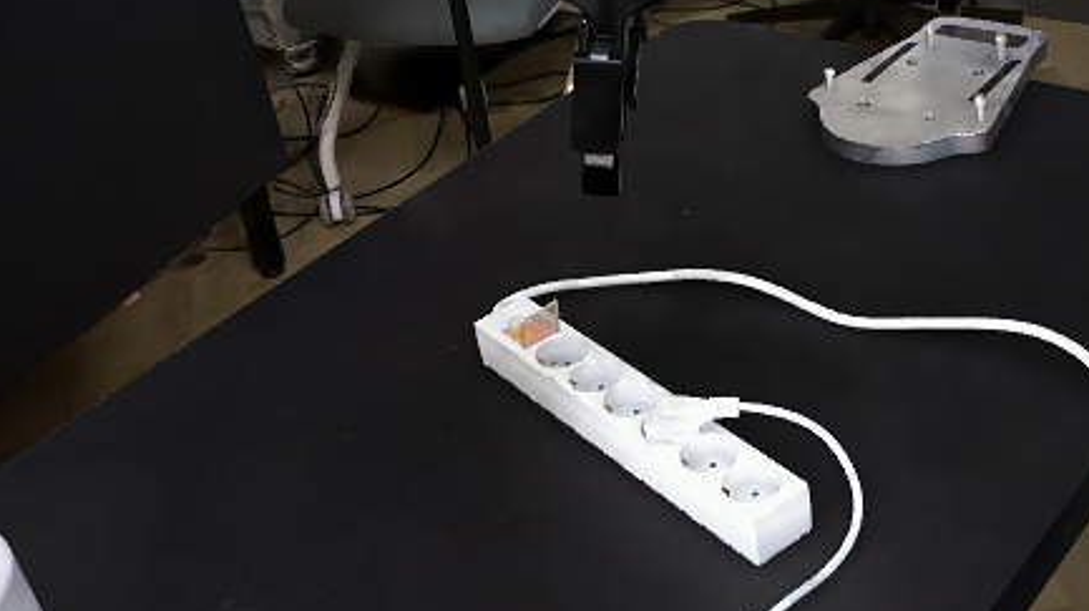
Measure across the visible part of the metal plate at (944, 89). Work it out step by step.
True size ≈ 22.2 cm
Edges: (810, 113), (1033, 70)
Size in pixels = √((1033 − 810)² + (113 − 70)²) = 227 px
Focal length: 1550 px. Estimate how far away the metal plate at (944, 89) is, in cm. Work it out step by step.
Depth = focal length × true size ÷ size in pixels = 1550 × 22.2 ÷ 227 = 151.6 cm
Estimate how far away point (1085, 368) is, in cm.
111.5
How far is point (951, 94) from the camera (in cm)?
145.9
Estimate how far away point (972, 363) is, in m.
1.14
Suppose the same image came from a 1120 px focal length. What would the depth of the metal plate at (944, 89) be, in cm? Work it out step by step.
Depth = focal length × true size ÷ size in pixels = 1120 × 22.2 ÷ 227 = 109.5 cm
